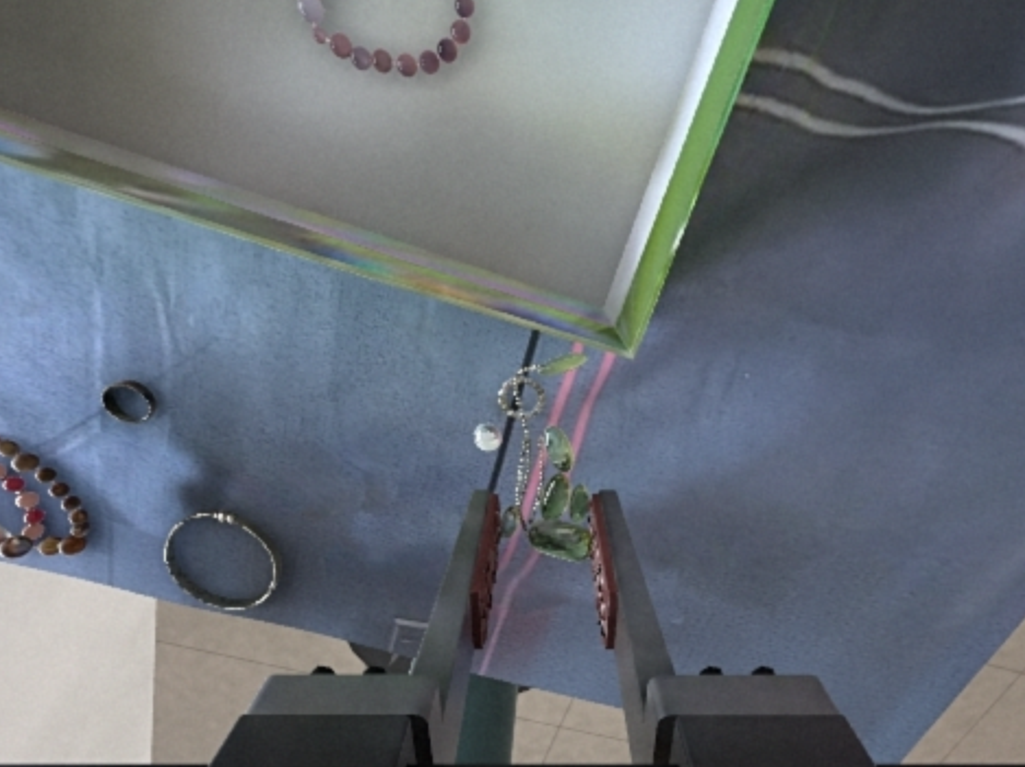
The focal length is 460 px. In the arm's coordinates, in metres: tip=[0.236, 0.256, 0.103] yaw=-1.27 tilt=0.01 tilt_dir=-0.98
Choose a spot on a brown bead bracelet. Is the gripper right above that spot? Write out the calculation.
Brown bead bracelet: pixel (14, 547)
Spot straight below the gripper: (544, 405)
Gap right in the picture ≈ -0.272 m
Gap up in the picture ≈ -0.074 m
Picture right, in the arm's axes = (cos(yaw), sin(yaw)) = (cos(-1.27), sin(-1.27)) = (0.296, -0.955)
Picture up, in the arm's axes = (-sin(yaw), cos(yaw)) = (0.955, 0.296)
Move = gap right × picture right + gap up × picture up = -0.272 × (0.296, -0.955) + (-0.074) × (0.955, 0.296) = (-0.151, 0.238) m
Goal = tip + move = (0.236, 0.256) + (-0.151, 0.238) = (0.085, 0.494) m
Length of the move = √((-0.151)² + 0.238²) = 0.282 m
Lined up (within 0.02 m)? 0.282 ≥ 0.02, so no
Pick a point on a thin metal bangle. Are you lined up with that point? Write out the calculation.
Thin metal bangle: pixel (215, 602)
Spot straight below the gripper: (544, 405)
Gap right in the picture ≈ -0.186 m
Gap up in the picture ≈ -0.118 m
Picture right, in the arm's axes = (cos(yaw), sin(yaw)) = (cos(-1.27), sin(-1.27)) = (0.296, -0.955)
Picture up, in the arm's axes = (-sin(yaw), cos(yaw)) = (0.955, 0.296)
Move = gap right × picture right + gap up × picture up = -0.186 × (0.296, -0.955) + (-0.118) × (0.955, 0.296) = (-0.168, 0.143) m
Goal = tip + move = (0.236, 0.256) + (-0.168, 0.143) = (0.068, 0.399) m
Length of the move = √((-0.168)² + 0.143²) = 0.221 m
Lined up (within 0.02 m)? 0.221 ≥ 0.02, so no
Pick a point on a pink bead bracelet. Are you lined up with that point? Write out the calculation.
Pink bead bracelet: pixel (462, 7)
Spot straight below the gripper: (544, 405)
Gap right in the picture ≈ -0.029 m
Gap up in the picture ≈ 0.155 m
Picture right, in the arm's axes = (cos(yaw), sin(yaw)) = (cos(-1.27), sin(-1.27)) = (0.296, -0.955)
Picture up, in the arm's axes = (-sin(yaw), cos(yaw)) = (0.955, 0.296)
Move = gap right × picture right + gap up × picture up = -0.029 × (0.296, -0.955) + 0.155 × (0.955, 0.296) = (0.139, 0.074) m
Goal = tip + move = (0.236, 0.256) + (0.139, 0.074) = (0.375, 0.330) m
Length of the move = √(0.139² + 0.074²) = 0.157 m
Lined up (within 0.02 m)? 0.157 ≥ 0.02, so no
